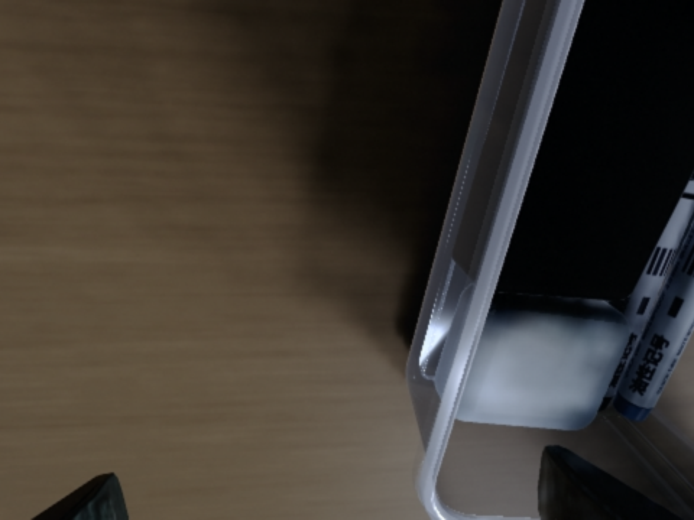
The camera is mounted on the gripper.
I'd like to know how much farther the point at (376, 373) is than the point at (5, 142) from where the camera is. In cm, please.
Around 4.7 cm.
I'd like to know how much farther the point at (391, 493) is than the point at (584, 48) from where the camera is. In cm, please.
Around 9.2 cm.
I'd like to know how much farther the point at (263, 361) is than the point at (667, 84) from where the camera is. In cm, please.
Around 5.4 cm.
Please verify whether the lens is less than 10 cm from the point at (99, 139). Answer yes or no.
No.
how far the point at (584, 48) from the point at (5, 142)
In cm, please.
Around 18.5 cm.
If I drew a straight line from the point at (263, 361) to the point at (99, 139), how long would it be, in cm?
Around 10.2 cm.
